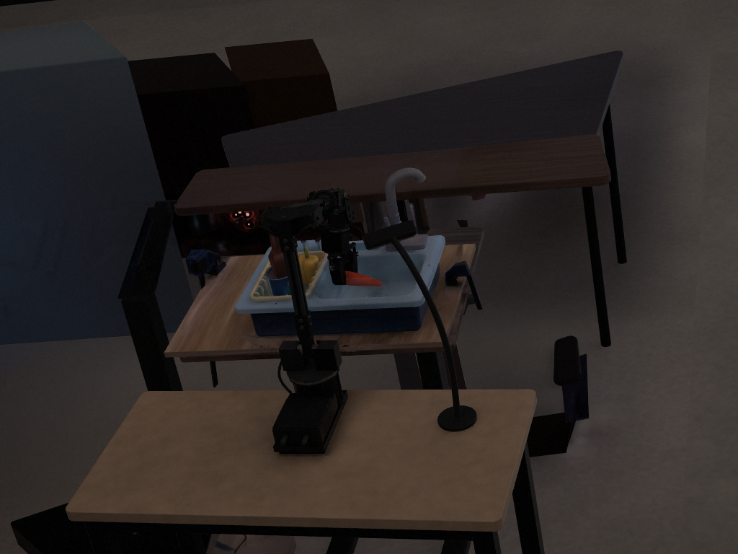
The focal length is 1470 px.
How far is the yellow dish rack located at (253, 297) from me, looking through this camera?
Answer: 293 cm
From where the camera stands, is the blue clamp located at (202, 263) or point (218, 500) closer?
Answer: point (218, 500)
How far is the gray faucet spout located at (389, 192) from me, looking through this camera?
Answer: 297 cm
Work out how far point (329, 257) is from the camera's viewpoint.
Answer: 287 cm
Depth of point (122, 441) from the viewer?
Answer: 279 cm
